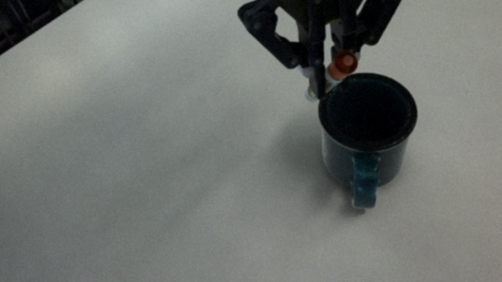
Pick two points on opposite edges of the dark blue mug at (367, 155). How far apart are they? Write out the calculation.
Physical size ≈ 14.8 cm
Edges: (367, 73), (367, 208)
Size in the image = 208 − 73 = 135 px
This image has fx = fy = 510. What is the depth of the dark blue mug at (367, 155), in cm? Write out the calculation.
Distance from the camera = focal length × physical size / size in the image = 510 × 14.8 / 135 = 55.9 cm
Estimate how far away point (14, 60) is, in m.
0.76
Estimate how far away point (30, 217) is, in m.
0.59
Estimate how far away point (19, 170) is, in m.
0.63
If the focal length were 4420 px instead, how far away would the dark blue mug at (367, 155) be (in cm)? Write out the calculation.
Distance from the camera = focal length × physical size / size in the image = 4420 × 14.8 / 135 = 484.6 cm
